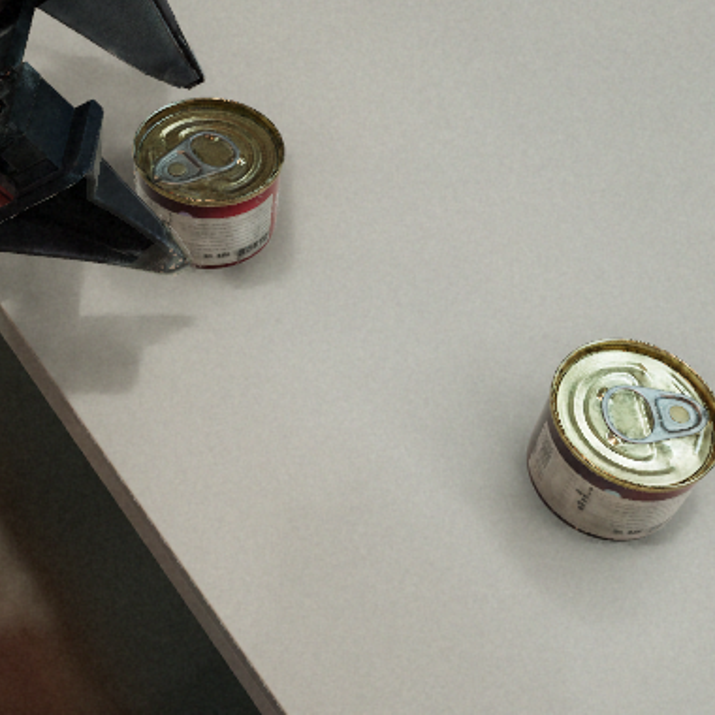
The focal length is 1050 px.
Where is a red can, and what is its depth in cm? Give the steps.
Location: (222, 181)
Opposite edges: (207, 97), (207, 269)
Size in the image = 269 - 97 = 172 px
Actual size: about 6.5 cm
Distance from the camera = focal length * actual size / size in the image = 1050 * 6.5 / 172 = 39.7 cm
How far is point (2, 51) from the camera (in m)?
0.28
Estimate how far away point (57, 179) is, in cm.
26.8
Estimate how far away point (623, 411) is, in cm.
32.6
